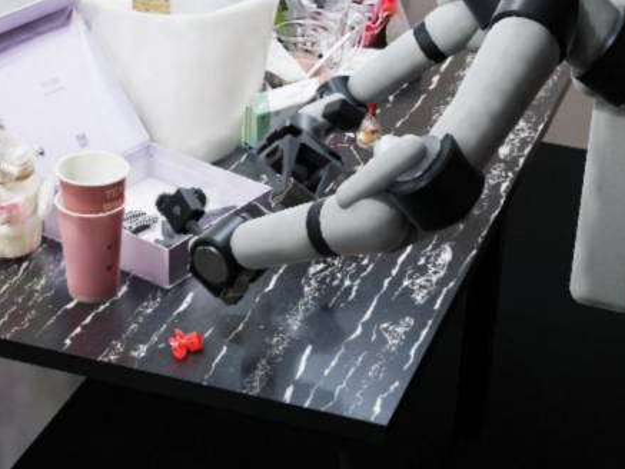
depth of the cream bottle at (15, 225)
I need it in centimetres. A rough figure will do. Say it as you would aloud.

Two hundred eighteen centimetres

Between the white curved panel at (190, 63) and the printed pink paper cup at (93, 185), which is nearer the lens?

The printed pink paper cup

Can you tell if point (405, 152) is closer to the camera than point (622, 352)?

Yes

Depth of point (162, 235) from the viewer? I need it in centimetres. A rough figure will do. Say it as you would aloud.

Two hundred twenty-eight centimetres

What's the z-distance of point (333, 439) from the camera? I need it in centimetres. A rough figure will do. Say it as you would aloud.

Two hundred five centimetres

Distance of point (193, 458) from the lens? I need it in centimetres. A rough figure will do. Say it as you would aloud.

Three hundred six centimetres

Depth of point (105, 416) from the viewer? I need it in centimetres. A rough figure will do. Say it as you would aloud.

Three hundred seventeen centimetres

